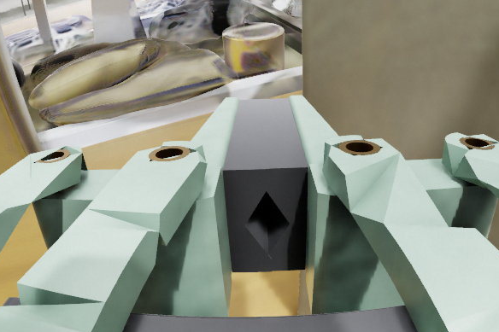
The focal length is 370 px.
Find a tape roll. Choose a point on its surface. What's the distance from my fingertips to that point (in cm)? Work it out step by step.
Where the fingertips would meet: pixel (265, 136), depth: about 10.7 cm
Tape roll: pixel (265, 41), depth: about 45.3 cm
Ahead = object depth - fingertip depth = 45.3 - 10.7 = 34.6 cm
Right of the fingertips: about 0.2 cm
Down from the fingertips: about -12.6 cm
Straight-line distance = sqrt(ahead^2 + right^2 + down^2) = sqrt(34.6^2 + 0.2^2 + (-12.6)^2) = 36.8 cm
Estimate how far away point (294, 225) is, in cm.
6.3
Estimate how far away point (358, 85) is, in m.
0.114
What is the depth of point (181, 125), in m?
0.419
